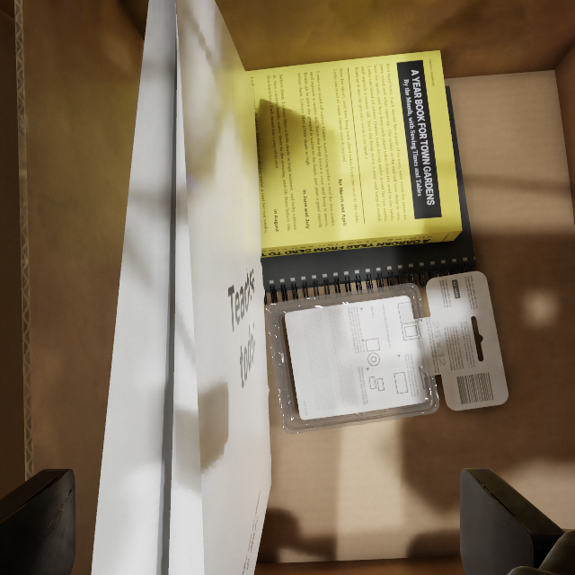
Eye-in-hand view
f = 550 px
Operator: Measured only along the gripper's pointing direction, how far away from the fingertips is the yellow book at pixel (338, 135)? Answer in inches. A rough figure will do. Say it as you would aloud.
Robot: eleven inches
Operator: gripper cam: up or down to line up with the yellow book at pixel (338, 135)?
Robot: up
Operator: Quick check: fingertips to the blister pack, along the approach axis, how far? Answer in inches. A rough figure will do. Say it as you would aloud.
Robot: eleven inches
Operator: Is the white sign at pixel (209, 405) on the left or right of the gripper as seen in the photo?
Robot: left
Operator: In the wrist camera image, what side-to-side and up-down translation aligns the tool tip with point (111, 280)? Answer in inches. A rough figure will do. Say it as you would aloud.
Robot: left by three inches, up by two inches
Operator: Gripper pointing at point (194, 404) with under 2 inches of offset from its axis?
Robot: yes
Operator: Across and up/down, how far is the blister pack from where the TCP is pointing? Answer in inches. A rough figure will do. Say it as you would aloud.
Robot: right by three inches, up by one inch
